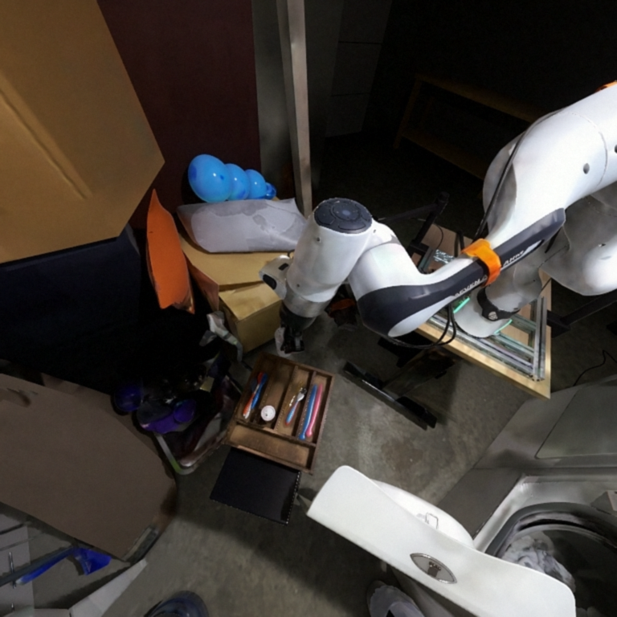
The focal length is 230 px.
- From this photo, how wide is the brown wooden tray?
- It measures about 11.3in.
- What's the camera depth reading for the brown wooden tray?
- Roughly 29.3in.
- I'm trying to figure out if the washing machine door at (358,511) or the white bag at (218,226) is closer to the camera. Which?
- It's the washing machine door.
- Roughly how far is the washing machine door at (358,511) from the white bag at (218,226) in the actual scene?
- Somewhere around 35.6in.
